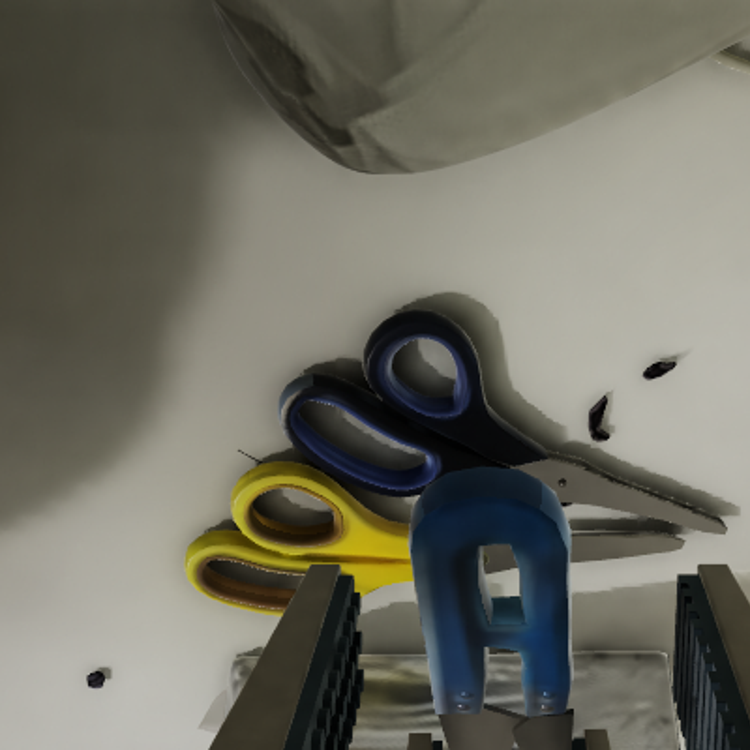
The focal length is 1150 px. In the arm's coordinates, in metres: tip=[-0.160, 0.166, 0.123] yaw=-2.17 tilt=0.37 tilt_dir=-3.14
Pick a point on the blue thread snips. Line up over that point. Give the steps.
Blue thread snips: at (531, 625)
Where the gripper would land: (368, 128)
Error right in the picture ~ 0.004 m
Error up in the picture ~ -0.007 m
Picture right, in the arm's axes = (cos(yaw), sin(yaw)) = (cos(-2.17), sin(-2.17)) = (-0.564, -0.826)
Picture up, in the arm's axes = (-sin(yaw), cos(yaw)) = (0.826, -0.564)
Move = error right * picture right + error up * picture up = 0.004 * (-0.564, -0.826) + (-0.007) * (0.826, -0.564) = (-0.008, 0.001) m
New position = tip + move = (-0.160, 0.166) + (-0.008, 0.001) = (-0.168, 0.167) m
Length of the move = sqrt((-0.008)**2 + 0.001**2) = 0.008 m
Lined up to begin with (within 0.02 m)? 0.008 < 0.02, so yes
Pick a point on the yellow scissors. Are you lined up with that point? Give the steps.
Yellow scissors: at (259, 546)
Where the gripper would land: (368, 128)
Error right in the picture ~ -0.050 m
Error up in the picture ~ -0.188 m
Picture right, in the arm's axes = (cos(yaw), sin(yaw)) = (cos(-2.17), sin(-2.17)) = (-0.564, -0.826)
Picture up, in the arm's axes = (-sin(yaw), cos(yaw)) = (0.826, -0.564)
Move = error right * picture right + error up * picture up = -0.050 * (-0.564, -0.826) + (-0.188) * (0.826, -0.564) = (-0.127, 0.147) m
New position = tip + move = (-0.160, 0.166) + (-0.127, 0.147) = (-0.287, 0.313) m
Length of the move = sqrt((-0.127)**2 + 0.147**2) = 0.194 m
Lined up (within 0.02 m)? 0.194 >= 0.02, so no
